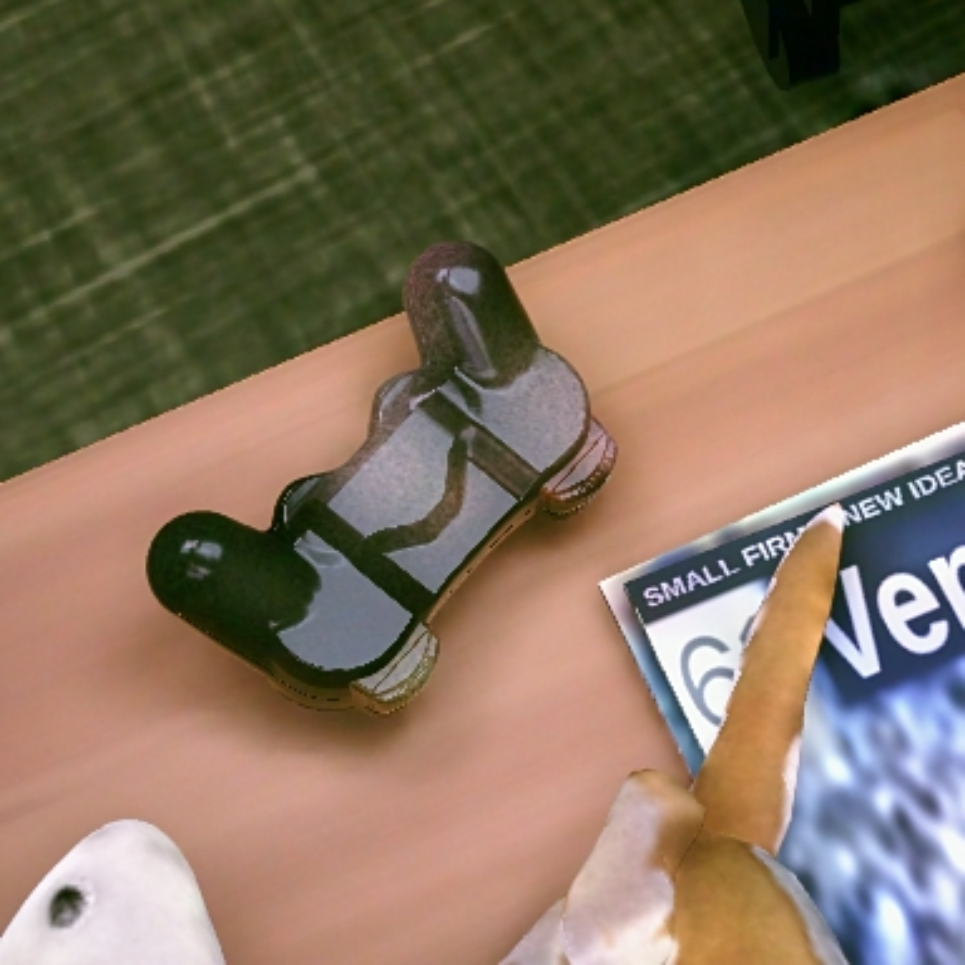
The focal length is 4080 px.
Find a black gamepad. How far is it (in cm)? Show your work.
Location: (383, 589)
Edge pixels: (244, 660), (542, 344)
Size in pixels = √((542 − 244)² + (660 − 344)²) = 434 px
Real size ≈ 13.9 cm
Distance = focal length × real size ÷ size in pixels = 4080 × 13.9 ÷ 434 = 130.7 cm
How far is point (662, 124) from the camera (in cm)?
190.2
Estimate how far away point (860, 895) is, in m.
1.233
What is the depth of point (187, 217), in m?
1.888
